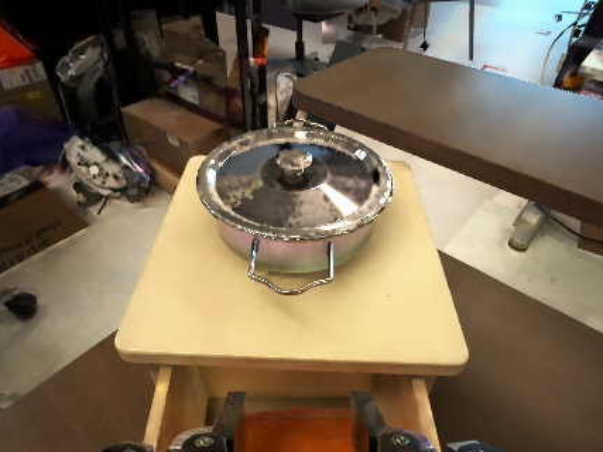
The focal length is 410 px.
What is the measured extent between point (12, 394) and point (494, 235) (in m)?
1.534

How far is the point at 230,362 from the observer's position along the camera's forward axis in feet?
0.552

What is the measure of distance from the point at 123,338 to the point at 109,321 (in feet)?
3.664

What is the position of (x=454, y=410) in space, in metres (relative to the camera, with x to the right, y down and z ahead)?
(0.097, 0.118, 0.262)

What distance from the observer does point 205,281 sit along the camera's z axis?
19.3cm

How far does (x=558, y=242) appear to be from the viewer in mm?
1447

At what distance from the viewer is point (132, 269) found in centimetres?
130.9

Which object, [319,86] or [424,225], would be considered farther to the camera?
[319,86]

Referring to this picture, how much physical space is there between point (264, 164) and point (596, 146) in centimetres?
21.2

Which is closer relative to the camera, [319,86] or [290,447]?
[290,447]

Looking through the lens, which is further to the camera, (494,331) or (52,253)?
(52,253)

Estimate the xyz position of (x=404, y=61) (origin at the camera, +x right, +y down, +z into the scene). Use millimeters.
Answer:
(94, -150, 374)

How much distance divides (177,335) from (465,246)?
4.576 feet

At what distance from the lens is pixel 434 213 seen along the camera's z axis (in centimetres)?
155.5

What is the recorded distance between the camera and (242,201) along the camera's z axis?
19.4 cm

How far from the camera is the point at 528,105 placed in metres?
0.307

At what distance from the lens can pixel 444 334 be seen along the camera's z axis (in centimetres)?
17.5
